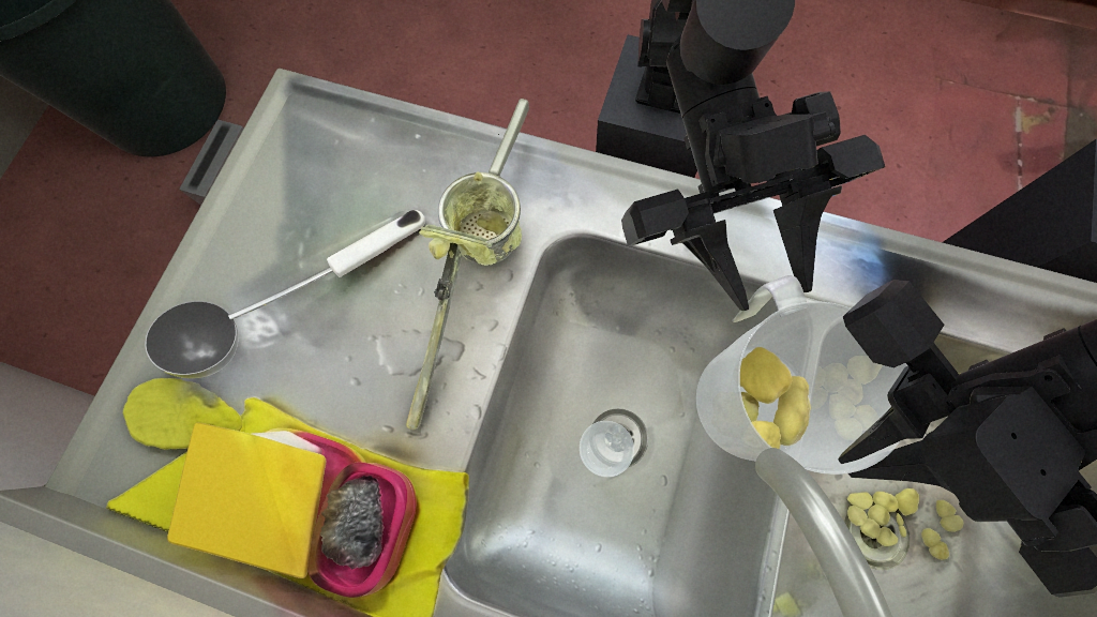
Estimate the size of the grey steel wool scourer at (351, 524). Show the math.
True size ≈ 7.9 cm
Edges: (349, 481), (354, 568)
Size in pixels = √((354 - 349)² + (568 - 481)²) = 87 px
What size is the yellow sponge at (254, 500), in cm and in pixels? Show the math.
True size ≈ 12.7 cm
Edges: (180, 482), (316, 516)
Size in pixels = √((316 - 180)² + (516 - 482)²) = 140 px
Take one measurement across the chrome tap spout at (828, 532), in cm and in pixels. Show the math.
True size ≈ 1.6 cm
Edges: (809, 544), (845, 523)
Size in pixels = √((845 - 809)² + (544 - 523)²) = 42 px
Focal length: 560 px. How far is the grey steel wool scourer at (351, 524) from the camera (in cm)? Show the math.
Distance from the camera = focal length × true size / size in pixels = 560 × 7.9 / 87 = 50.9 cm
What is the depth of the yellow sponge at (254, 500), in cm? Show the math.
Distance from the camera = focal length × true size / size in pixels = 560 × 12.7 / 140 = 50.8 cm
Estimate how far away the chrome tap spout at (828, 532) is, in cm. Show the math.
Distance from the camera = focal length × true size / size in pixels = 560 × 1.6 / 42 = 21.3 cm
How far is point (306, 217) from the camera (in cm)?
68.0
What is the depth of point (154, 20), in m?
1.566
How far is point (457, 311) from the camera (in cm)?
64.1
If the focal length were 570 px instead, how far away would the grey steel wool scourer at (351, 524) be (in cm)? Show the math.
Distance from the camera = focal length × true size / size in pixels = 570 × 7.9 / 87 = 51.8 cm
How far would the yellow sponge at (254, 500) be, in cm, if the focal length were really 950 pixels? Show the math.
Distance from the camera = focal length × true size / size in pixels = 950 × 12.7 / 140 = 86.2 cm
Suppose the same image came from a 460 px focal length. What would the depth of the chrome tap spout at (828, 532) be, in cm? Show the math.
Distance from the camera = focal length × true size / size in pixels = 460 × 1.6 / 42 = 17.5 cm
